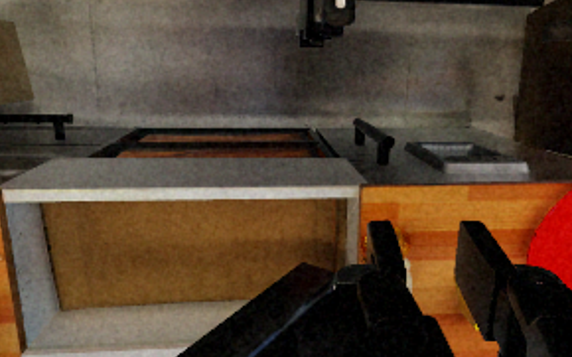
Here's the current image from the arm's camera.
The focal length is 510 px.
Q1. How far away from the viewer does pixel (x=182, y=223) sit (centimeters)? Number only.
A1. 56

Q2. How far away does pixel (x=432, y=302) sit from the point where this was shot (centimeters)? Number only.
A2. 50

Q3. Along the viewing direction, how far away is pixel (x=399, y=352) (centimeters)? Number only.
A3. 9

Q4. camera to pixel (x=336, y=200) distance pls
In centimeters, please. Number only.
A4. 56

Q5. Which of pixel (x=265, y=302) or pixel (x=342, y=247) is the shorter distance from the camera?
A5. pixel (x=265, y=302)

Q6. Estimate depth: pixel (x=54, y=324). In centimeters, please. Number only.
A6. 55

